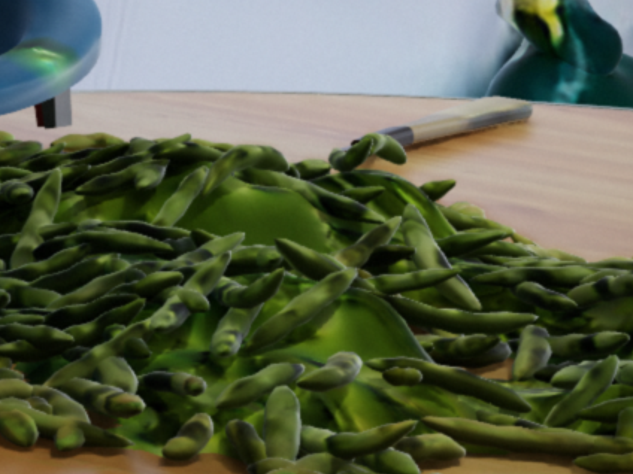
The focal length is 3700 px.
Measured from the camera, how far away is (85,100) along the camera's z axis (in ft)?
5.521

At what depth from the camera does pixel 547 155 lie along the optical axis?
1656 millimetres

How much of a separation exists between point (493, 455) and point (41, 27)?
0.194 m

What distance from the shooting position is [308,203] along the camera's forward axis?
4.460 feet

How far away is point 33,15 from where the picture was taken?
1.178m

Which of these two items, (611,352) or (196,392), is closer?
(196,392)

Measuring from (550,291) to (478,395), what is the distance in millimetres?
123

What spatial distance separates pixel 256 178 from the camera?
138.5cm

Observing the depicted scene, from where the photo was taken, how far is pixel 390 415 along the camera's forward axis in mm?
1147

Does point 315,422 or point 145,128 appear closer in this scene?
point 315,422

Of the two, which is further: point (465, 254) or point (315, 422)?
point (465, 254)

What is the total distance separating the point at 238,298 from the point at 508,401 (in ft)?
0.305

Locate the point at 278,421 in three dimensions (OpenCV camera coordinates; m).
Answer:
(-0.011, 0.055, 1.108)

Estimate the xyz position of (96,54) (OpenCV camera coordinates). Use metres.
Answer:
(-0.069, -0.057, 1.153)

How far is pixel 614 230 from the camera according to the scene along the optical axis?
150.6 centimetres

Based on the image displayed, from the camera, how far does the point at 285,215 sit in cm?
134.7

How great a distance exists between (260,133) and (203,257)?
395 millimetres
